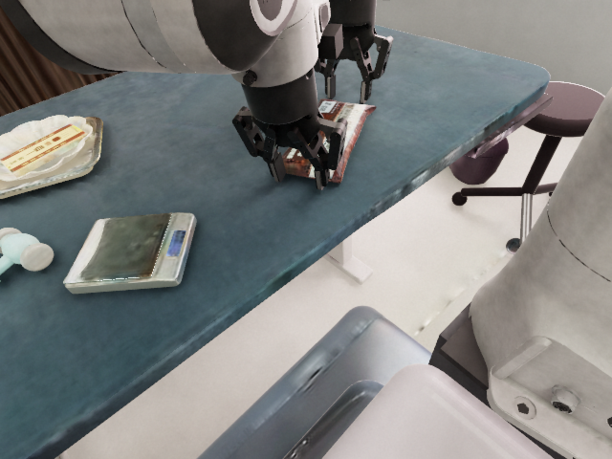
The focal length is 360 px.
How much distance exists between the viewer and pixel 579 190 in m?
0.197

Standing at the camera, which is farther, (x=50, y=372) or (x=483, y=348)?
(x=50, y=372)

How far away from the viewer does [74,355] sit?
13.79 inches

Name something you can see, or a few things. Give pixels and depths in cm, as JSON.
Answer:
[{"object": "light blue toy hammer", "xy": [28, 250], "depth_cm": 40.6}, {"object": "digital scale", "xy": [104, 259], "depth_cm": 40.8}]

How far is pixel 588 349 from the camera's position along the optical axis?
223mm

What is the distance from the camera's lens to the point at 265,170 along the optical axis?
0.524 m

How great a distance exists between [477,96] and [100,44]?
0.584 m

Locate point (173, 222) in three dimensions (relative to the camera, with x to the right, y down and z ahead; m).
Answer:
(-0.164, -0.009, 0.444)

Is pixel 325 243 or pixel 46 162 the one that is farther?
pixel 46 162

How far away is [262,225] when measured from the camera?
17.65 inches

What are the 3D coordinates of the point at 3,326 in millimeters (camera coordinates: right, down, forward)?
(-321, 103, 381)

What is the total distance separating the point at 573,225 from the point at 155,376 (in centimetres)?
35.8

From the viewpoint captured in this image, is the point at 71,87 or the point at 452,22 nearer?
the point at 71,87

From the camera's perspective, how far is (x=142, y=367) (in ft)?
1.100

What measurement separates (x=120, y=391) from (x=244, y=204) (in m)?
0.252

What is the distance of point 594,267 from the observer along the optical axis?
0.200 meters

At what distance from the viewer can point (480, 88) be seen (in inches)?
24.78

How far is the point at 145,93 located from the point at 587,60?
185.5cm
